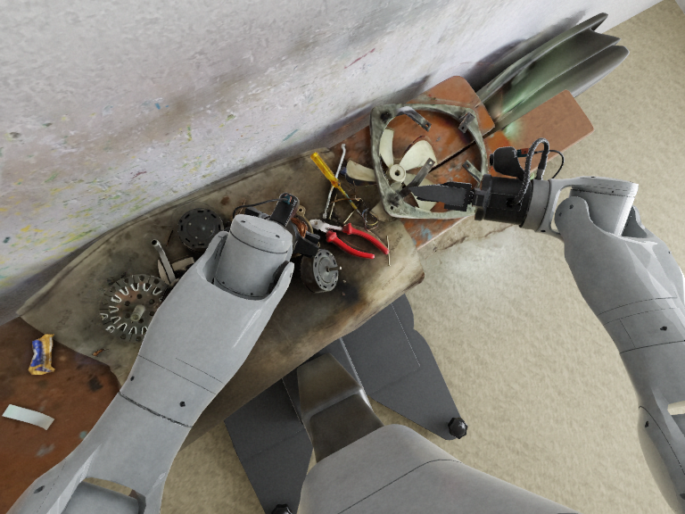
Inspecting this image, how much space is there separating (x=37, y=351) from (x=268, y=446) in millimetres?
699

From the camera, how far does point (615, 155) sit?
1538 millimetres

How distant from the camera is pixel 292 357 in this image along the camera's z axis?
0.806 m

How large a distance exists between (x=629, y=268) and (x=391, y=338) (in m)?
0.858

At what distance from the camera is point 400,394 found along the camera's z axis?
118.9 cm

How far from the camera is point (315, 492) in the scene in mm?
316

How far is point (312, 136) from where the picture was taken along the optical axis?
87.2cm

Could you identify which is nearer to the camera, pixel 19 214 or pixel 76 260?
pixel 19 214

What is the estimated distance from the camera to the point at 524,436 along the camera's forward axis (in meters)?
1.289

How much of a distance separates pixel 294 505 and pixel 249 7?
127.5 centimetres

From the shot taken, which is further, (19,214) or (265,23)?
(19,214)

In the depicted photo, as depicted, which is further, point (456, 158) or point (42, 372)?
point (456, 158)

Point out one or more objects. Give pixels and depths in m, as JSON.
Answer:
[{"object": "snack wrapper", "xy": [40, 357], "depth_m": 0.675}, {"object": "grey fan motor", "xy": [321, 272], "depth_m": 0.722}, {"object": "white paper slip", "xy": [10, 411], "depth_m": 0.656}, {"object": "red handled pliers", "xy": [317, 222], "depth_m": 0.792}, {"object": "slotted metal disc", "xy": [136, 305], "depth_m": 0.677}]

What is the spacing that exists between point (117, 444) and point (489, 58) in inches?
50.39

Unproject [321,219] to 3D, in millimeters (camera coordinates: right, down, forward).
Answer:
(-49, -87, 810)

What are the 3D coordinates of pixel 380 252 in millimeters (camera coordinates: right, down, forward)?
(90, -9, 819)

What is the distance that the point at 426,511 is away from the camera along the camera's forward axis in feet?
0.714

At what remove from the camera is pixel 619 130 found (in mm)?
1562
